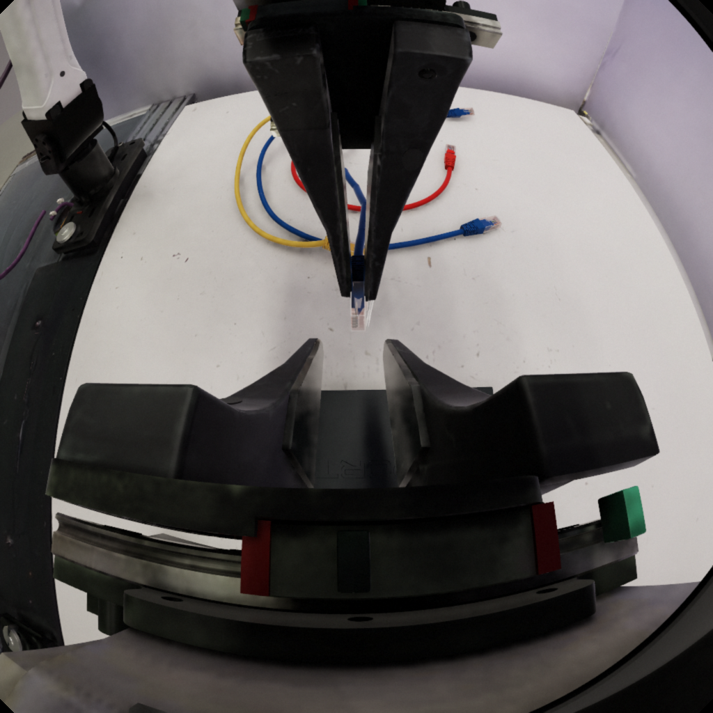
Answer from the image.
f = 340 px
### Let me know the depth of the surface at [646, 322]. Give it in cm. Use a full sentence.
The camera is separated from the surface at [646, 322] by 26.1 centimeters.

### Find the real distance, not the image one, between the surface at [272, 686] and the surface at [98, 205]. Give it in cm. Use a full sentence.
The estimated distance from the surface at [98, 205] to the surface at [272, 686] is 46.0 centimeters.

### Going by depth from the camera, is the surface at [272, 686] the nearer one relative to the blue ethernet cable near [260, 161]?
yep

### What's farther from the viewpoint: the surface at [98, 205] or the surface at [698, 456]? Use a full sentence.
For the surface at [98, 205] versus the surface at [698, 456], the deeper object is the surface at [98, 205].

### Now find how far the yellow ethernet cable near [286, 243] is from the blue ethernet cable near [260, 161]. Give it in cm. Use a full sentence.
Measured point to point, the blue ethernet cable near [260, 161] and the yellow ethernet cable near [286, 243] are 11.9 centimeters apart.

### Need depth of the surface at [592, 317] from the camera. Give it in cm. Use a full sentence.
In this image, the depth of the surface at [592, 317] is roughly 26.2 centimeters.

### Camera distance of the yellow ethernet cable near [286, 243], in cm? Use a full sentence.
The range from the camera to the yellow ethernet cable near [286, 243] is 28.1 centimeters.

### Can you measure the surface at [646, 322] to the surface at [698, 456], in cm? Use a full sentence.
The straight-line distance between the surface at [646, 322] and the surface at [698, 456] is 15.2 centimeters.

